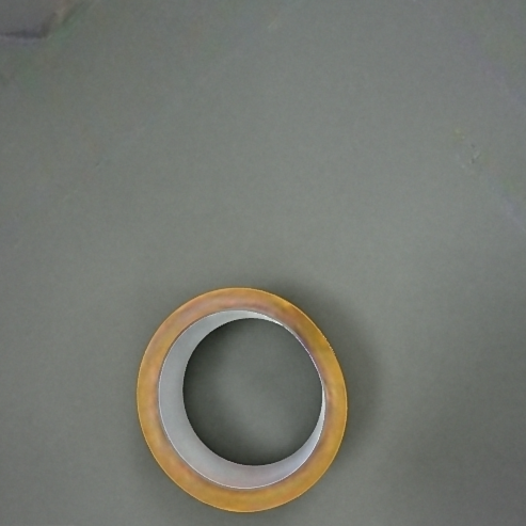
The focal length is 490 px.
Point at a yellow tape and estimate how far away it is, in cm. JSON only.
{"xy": [185, 468], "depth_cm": 21.1}
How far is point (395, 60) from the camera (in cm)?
27.0
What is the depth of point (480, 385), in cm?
25.2
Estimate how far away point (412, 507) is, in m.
0.247
